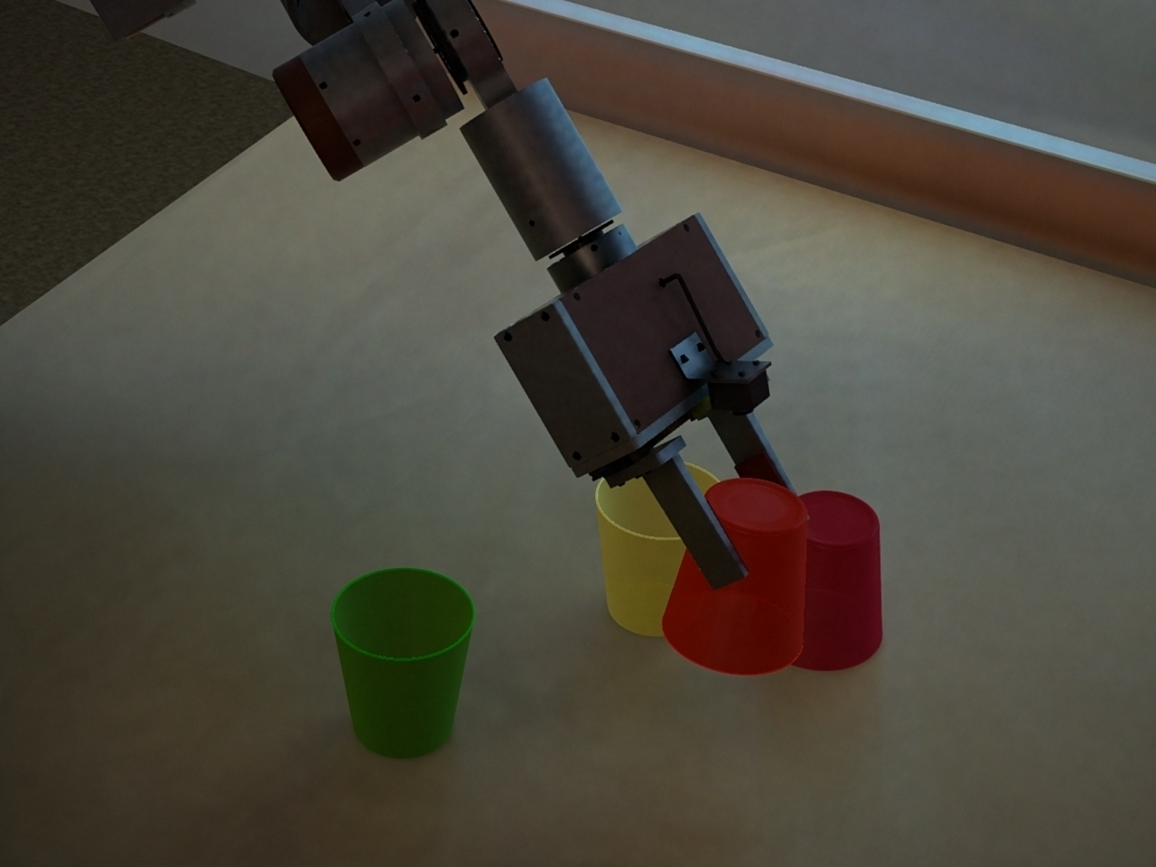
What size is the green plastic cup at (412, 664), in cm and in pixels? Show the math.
Real span ~ 10.2 cm
Opposite edges: (393, 568), (430, 752)
Span in pixels = sqrt((430 - 393)**2 + (752 - 568)**2) = 188 px
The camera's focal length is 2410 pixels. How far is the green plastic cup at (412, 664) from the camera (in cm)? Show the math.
Depth = focal length * real span / span in pixels = 2410 * 10.2 / 188 = 130.8 cm
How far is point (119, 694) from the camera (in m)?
1.337
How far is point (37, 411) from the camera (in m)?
1.552
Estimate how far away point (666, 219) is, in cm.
178.4
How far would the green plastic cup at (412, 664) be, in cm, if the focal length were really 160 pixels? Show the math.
Depth = focal length * real span / span in pixels = 160 * 10.2 / 188 = 8.7 cm
